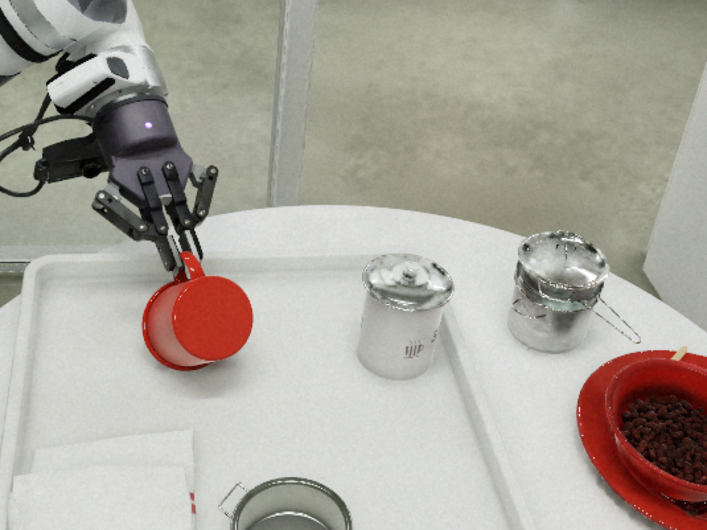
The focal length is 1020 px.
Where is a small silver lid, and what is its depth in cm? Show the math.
Location: (414, 283)
Edge pixels: (363, 282), (452, 282)
Size in pixels = 452 - 363 = 89 px
True size: about 9.1 cm
Distance from the camera = focal length * true size / size in pixels = 1020 * 9.1 / 89 = 104.3 cm
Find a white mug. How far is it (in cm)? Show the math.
Location: (393, 337)
Edge pixels: (358, 331), (434, 346)
Size in pixels = sqrt((434 - 358)^2 + (346 - 331)^2) = 77 px
True size: about 7.9 cm
Distance from the camera = focal length * true size / size in pixels = 1020 * 7.9 / 77 = 104.6 cm
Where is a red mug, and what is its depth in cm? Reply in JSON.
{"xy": [171, 331], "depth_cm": 94.5}
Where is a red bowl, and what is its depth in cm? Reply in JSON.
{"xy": [685, 386], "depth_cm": 103.9}
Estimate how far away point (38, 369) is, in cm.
99.6
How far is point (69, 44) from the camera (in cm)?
98.1
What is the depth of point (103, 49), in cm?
100.6
